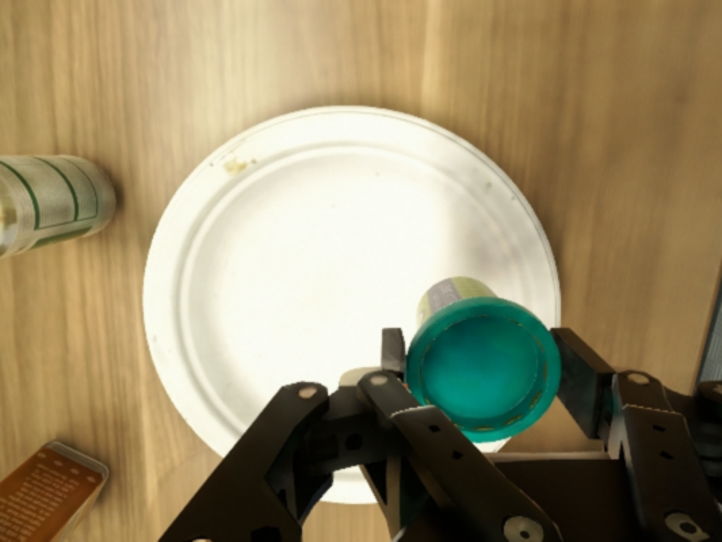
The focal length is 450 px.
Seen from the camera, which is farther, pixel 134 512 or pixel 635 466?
pixel 134 512

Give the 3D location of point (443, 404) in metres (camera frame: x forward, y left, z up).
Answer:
(0.154, -0.029, -0.046)

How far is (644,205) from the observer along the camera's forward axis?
227 mm

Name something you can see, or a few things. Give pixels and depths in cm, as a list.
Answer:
- white bottle [6, 199]: 17.5 cm

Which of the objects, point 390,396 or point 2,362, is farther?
point 2,362

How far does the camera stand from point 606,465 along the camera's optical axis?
0.09m

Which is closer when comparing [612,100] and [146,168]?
[612,100]

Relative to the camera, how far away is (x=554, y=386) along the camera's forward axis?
0.14 m

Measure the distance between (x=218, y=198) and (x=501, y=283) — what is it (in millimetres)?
151

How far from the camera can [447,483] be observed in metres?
0.07

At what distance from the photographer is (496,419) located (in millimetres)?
153

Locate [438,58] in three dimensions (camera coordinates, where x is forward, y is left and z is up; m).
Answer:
(0.216, -0.038, 0.103)

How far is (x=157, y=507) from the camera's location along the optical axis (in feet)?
0.97

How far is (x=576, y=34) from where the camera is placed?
0.686 feet

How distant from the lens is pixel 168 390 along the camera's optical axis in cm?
25.0

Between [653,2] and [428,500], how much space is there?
0.794ft

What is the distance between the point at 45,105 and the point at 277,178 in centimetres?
12.4

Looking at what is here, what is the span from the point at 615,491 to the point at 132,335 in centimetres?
25.7
